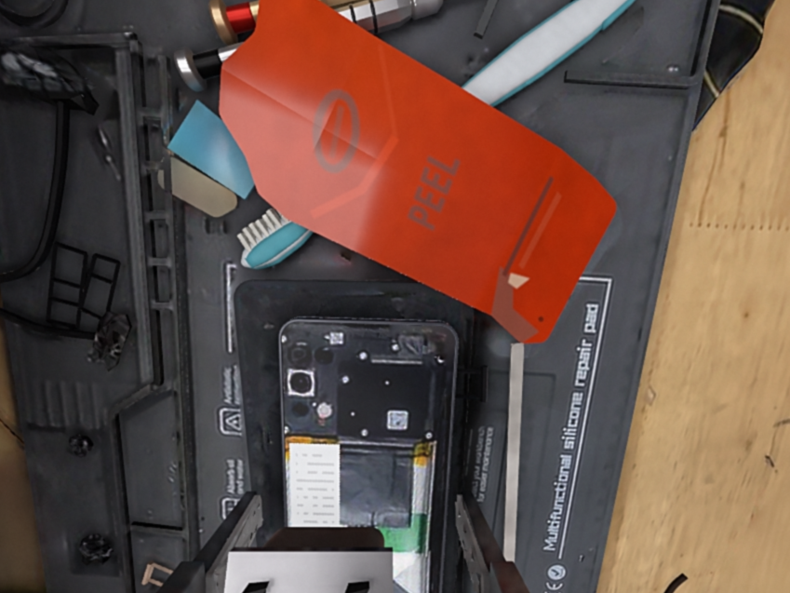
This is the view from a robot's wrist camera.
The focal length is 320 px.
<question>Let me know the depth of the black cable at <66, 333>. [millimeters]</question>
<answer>150 mm</answer>
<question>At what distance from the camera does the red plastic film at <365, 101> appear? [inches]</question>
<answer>4.9 in</answer>
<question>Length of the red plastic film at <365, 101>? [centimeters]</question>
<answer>16.9 cm</answer>
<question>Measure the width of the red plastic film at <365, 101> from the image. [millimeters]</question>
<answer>74 mm</answer>
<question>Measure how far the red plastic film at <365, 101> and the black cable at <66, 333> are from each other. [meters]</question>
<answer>0.169 m</answer>
